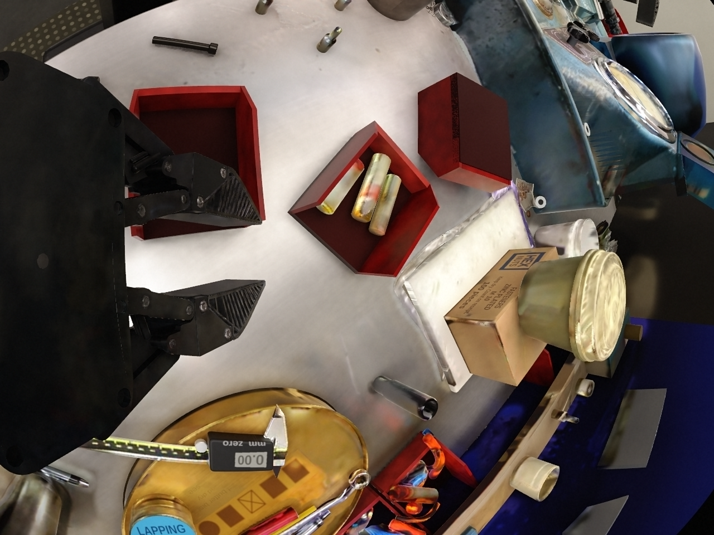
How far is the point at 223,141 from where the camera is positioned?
0.287m

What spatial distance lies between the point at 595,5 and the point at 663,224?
566 mm

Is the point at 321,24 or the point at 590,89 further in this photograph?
the point at 590,89

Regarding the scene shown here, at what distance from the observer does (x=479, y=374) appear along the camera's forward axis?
17.42 inches

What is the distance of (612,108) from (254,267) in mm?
524

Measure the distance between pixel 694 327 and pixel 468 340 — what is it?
1.465 ft

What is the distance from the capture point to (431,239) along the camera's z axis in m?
0.431

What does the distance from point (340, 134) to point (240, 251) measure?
0.552 ft

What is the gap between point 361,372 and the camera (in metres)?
0.384

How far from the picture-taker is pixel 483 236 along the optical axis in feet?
1.526

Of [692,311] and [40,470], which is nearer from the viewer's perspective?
[40,470]

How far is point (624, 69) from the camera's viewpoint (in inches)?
16.06

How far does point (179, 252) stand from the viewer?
0.283 meters

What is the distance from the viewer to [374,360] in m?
0.392

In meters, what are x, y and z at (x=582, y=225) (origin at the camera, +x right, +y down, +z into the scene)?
(0.363, -0.068, 0.473)

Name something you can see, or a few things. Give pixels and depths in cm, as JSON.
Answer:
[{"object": "digital caliper", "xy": [255, 458], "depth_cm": 26.1}, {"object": "small cream cup", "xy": [530, 476], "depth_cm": 34.8}]

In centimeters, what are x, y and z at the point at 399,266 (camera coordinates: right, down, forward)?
(3.9, -0.1, 31.4)

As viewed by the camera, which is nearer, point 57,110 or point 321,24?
point 57,110
